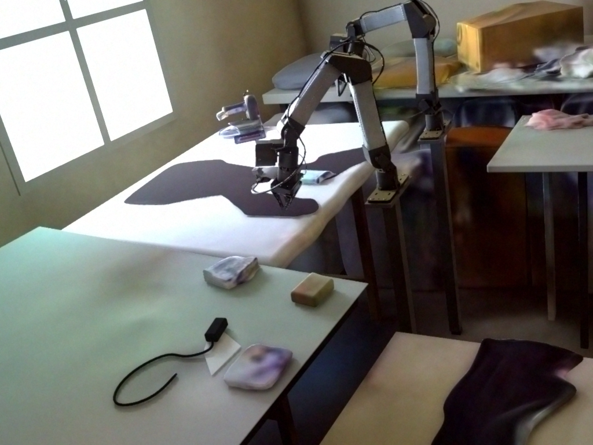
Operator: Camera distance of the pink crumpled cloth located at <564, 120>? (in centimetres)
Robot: 242 centimeters.
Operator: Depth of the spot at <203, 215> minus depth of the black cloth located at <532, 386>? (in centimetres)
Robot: 73 centimeters.
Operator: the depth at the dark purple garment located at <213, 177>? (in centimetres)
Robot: 244 centimeters.
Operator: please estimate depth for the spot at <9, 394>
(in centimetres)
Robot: 140 centimeters.
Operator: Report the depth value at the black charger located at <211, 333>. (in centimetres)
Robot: 145 centimeters.
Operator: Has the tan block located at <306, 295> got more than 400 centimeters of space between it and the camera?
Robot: No.
